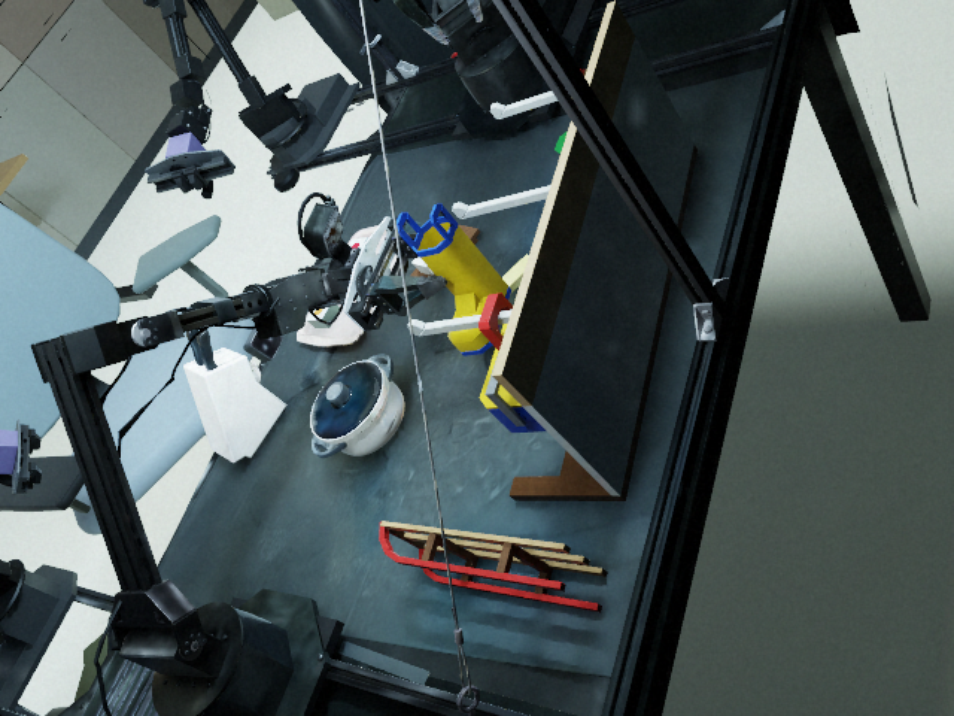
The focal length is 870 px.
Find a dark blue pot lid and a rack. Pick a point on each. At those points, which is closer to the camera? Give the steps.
Dark blue pot lid: at (361, 394), depth ≈ 105.4 cm
Rack: at (571, 378), depth ≈ 77.4 cm
Compare the depths: 77.4 < 105.4
Closer to the camera: rack
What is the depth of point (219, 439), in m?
1.21
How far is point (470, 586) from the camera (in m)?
0.87
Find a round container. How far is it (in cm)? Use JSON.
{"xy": [374, 421], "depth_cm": 104.5}
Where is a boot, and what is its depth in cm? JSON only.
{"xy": [436, 252], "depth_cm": 94.3}
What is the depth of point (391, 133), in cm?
151.0
